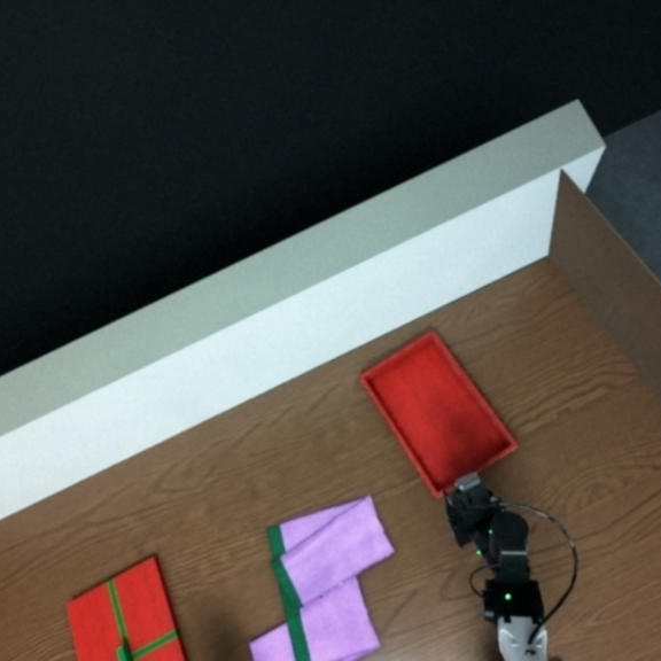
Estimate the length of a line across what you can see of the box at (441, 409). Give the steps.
Real span ≈ 20.4 cm
Opposite edges: (397, 438), (475, 388)
Apparent span = √((475 − 397)² + (438 − 388)²) = 93 px
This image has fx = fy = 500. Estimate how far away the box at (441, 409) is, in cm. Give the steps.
Depth = focal length × real span / apparent span = 500 × 20.4 / 93 = 109.7 cm
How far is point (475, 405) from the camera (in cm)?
111.6
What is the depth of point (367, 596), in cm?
101.8
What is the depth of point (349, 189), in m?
1.763
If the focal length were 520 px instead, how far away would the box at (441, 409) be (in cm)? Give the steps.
Depth = focal length × real span / apparent span = 520 × 20.4 / 93 = 114.1 cm
